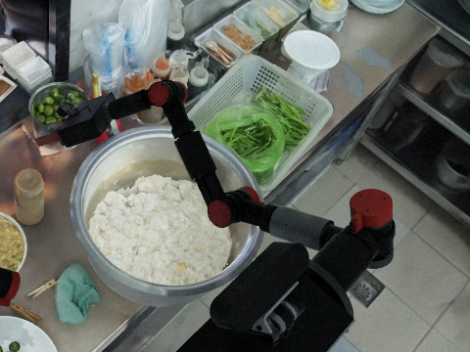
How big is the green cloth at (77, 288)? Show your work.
Real size ≈ 14.1 cm
Edges: (77, 264), (77, 323)
Size in the image = 323 − 264 = 59 px
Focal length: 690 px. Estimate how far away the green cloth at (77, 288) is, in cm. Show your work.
Distance = focal length × real size / size in the image = 690 × 14.1 / 59 = 164.9 cm
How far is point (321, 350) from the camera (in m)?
1.029
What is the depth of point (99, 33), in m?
1.729
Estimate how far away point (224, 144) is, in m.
1.758
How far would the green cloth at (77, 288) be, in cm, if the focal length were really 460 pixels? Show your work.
Distance = focal length × real size / size in the image = 460 × 14.1 / 59 = 109.9 cm
